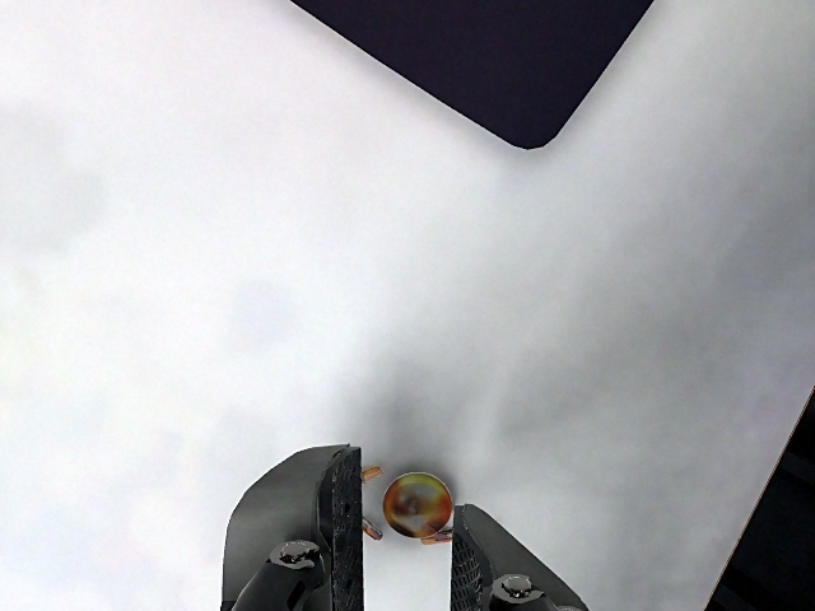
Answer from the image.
what is distance of the shiny round button to the camera
I need it in centimeters. A rough figure will do. Format: JSON
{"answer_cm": 21}
what is distance of the point at [460, 369] to the camera
I need it in centimeters. A rough figure will do. Format: JSON
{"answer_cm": 21}
what is distance of the point at [567, 327] to the camera
I need it in centimeters. A rough figure will do. Format: JSON
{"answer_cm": 20}
what is distance of the point at [535, 320] to the camera
I need it in centimeters. A rough figure will do. Format: JSON
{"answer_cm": 20}
gripper axis vs the point at [567, 327]: inside 2.9 cm? Format: JSON
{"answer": false}
